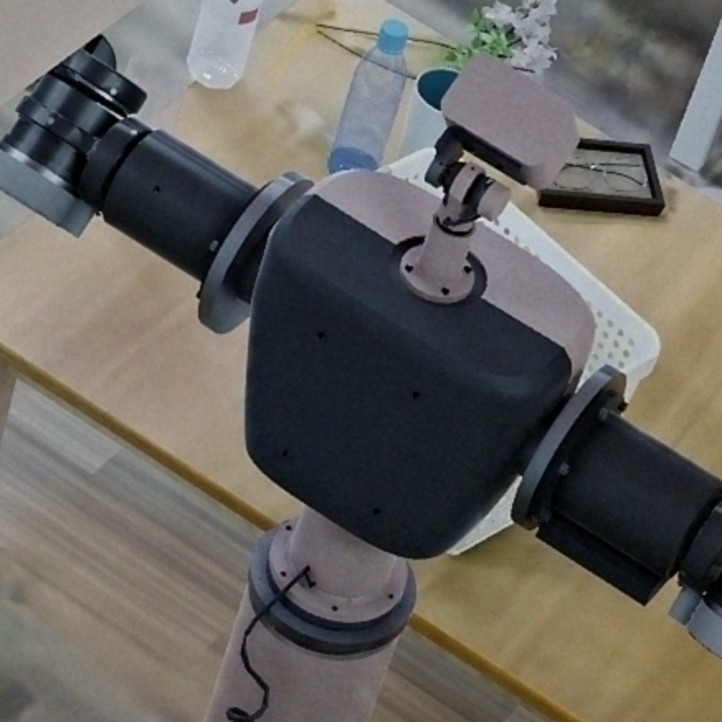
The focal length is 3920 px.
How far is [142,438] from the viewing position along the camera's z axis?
4.070 meters

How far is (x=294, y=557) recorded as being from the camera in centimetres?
375.3

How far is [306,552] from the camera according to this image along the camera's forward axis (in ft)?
12.238

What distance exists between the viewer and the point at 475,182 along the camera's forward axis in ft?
11.245

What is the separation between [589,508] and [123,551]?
1561 millimetres

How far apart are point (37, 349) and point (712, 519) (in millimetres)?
942

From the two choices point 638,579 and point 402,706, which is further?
point 402,706

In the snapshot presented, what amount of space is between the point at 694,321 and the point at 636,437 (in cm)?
90.8

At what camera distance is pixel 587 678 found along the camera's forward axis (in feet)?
13.034

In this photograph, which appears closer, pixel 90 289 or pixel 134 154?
pixel 134 154

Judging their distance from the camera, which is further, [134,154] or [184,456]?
[184,456]

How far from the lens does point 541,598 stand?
13.238 ft

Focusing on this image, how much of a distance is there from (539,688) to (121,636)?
1.028 meters

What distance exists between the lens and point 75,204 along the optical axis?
3659 millimetres

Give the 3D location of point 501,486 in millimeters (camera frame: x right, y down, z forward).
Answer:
(127, 114, 3553)

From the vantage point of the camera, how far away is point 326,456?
11.734ft

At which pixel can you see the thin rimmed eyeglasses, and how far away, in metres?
[577,166], 4.486 metres

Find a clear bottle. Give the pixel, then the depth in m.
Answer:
(356, 119), 4.335 m

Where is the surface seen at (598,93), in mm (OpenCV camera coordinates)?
(353, -397, 5814)
